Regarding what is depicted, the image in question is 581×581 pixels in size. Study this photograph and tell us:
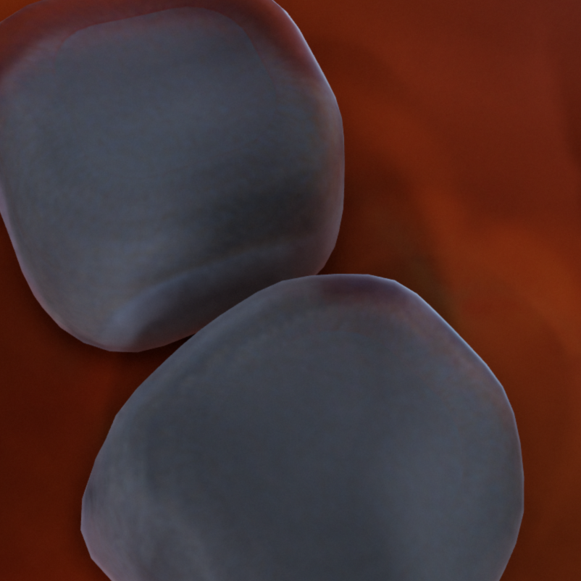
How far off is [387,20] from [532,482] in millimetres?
157

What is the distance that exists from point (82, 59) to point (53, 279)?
0.167ft

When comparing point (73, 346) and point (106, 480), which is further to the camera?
point (73, 346)

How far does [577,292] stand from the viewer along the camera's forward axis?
197mm

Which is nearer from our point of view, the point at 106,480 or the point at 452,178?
the point at 106,480

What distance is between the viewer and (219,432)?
11.9 centimetres

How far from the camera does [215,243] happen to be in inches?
5.33

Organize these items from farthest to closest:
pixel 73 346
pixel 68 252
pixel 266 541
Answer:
pixel 73 346 > pixel 68 252 > pixel 266 541

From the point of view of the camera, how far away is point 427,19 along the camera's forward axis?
23.4 centimetres

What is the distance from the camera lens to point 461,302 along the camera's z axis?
19.1 cm

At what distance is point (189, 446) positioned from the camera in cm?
11.8

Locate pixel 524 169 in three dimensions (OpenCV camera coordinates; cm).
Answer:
(7.4, -3.8, 21.3)

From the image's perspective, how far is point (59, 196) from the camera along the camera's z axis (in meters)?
0.138

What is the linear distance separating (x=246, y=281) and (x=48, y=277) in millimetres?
41

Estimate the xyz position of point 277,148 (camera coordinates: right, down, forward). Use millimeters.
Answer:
(-3, -29, 140)

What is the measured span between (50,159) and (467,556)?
4.39 inches

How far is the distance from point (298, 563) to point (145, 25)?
4.74 inches

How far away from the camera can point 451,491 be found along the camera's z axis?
0.382 ft

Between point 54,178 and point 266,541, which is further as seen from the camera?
point 54,178

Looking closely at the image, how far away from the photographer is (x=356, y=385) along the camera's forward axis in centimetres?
12.5

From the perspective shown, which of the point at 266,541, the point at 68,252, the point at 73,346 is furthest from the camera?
the point at 73,346

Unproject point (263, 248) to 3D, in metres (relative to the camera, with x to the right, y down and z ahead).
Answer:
(-0.006, -0.009, 0.141)

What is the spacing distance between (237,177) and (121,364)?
6.4 centimetres
